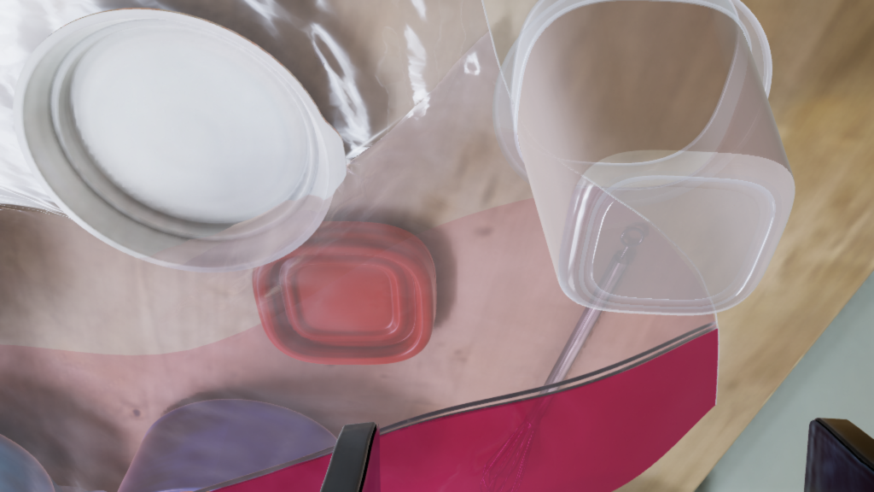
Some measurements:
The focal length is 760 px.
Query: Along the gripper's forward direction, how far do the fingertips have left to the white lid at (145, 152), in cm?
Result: 9.1 cm
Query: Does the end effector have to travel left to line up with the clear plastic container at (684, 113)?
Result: No
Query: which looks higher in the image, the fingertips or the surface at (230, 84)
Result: The surface at (230, 84)
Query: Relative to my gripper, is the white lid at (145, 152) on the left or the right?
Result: Left
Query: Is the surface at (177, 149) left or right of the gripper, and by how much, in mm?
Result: Left: 116 mm
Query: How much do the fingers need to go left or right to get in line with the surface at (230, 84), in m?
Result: Left: 0.094 m
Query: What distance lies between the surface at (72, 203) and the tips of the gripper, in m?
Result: 0.179 m
